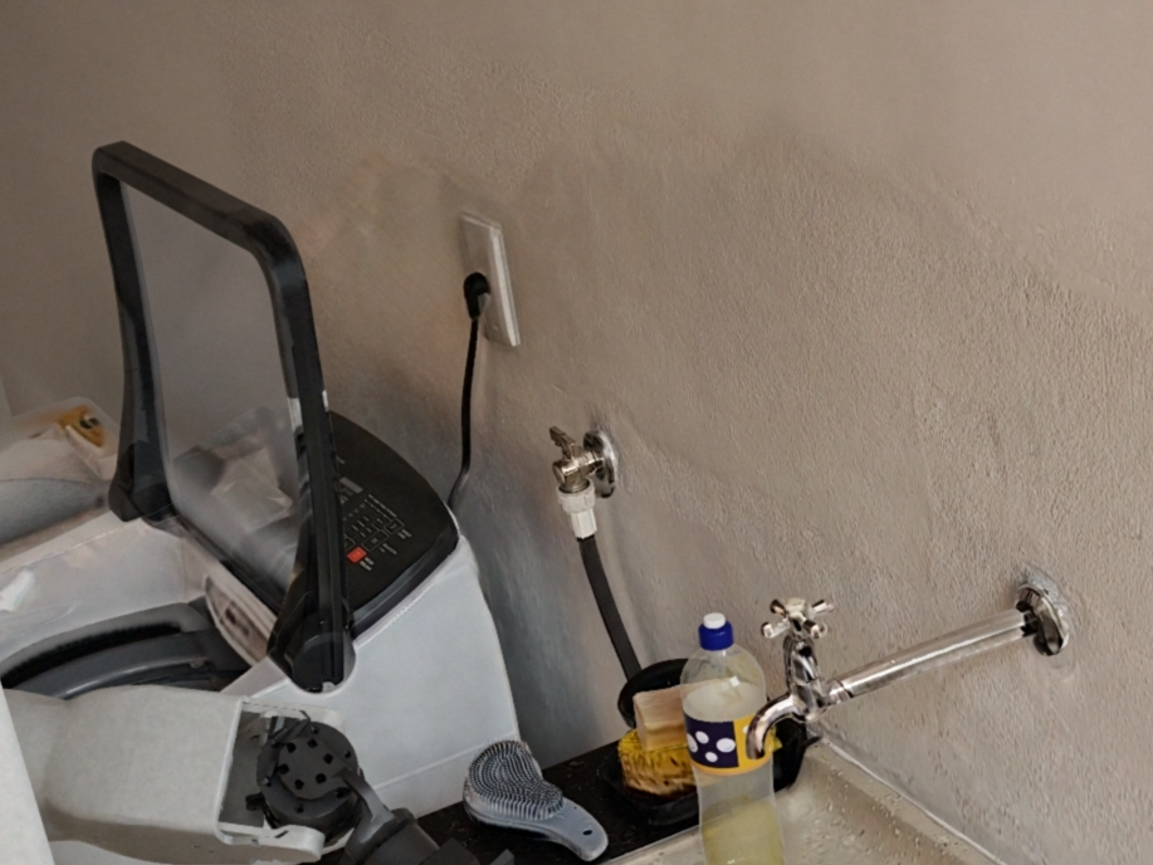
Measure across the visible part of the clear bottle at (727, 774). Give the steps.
True size ~ 5.5 cm
Endpoints: (695, 778), (771, 769)
Size in pixels = sqrt((771 - 695)**2 + (778 - 769)**2) = 77 px
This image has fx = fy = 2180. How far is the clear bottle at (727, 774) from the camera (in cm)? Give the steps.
Depth = focal length * true size / size in pixels = 2180 * 5.5 / 77 = 155.7 cm
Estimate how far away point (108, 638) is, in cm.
242.2
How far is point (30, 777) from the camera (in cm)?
134.9
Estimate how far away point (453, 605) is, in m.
1.980
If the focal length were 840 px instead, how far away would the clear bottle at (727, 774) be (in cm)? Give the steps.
Depth = focal length * true size / size in pixels = 840 * 5.5 / 77 = 60.0 cm
